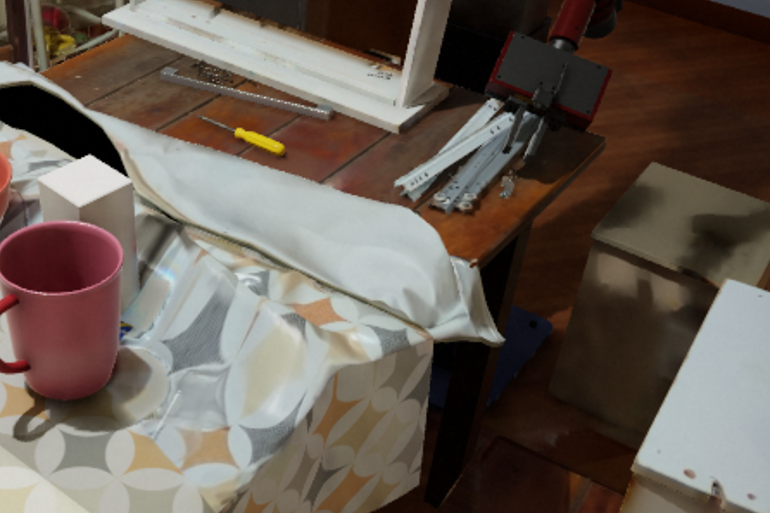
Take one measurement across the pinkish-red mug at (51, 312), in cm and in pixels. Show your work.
Actual span: about 17.9 cm
Endpoints: (45, 396), (58, 221)
Span in the image = sqrt((58 - 45)^2 + (396 - 221)^2) = 175 px
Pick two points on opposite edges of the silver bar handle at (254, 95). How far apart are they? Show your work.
Actual span: about 28.6 cm
Endpoints: (160, 73), (332, 113)
Span in the image = sqrt((332 - 160)^2 + (113 - 73)^2) = 177 px
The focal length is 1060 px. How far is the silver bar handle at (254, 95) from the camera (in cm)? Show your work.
Depth = focal length * actual span / span in the image = 1060 * 28.6 / 177 = 171.3 cm
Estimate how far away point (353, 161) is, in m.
1.50
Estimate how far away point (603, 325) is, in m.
2.14
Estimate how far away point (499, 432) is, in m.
2.20
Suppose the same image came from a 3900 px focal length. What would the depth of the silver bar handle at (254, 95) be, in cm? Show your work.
Depth = focal length * actual span / span in the image = 3900 * 28.6 / 177 = 630.2 cm
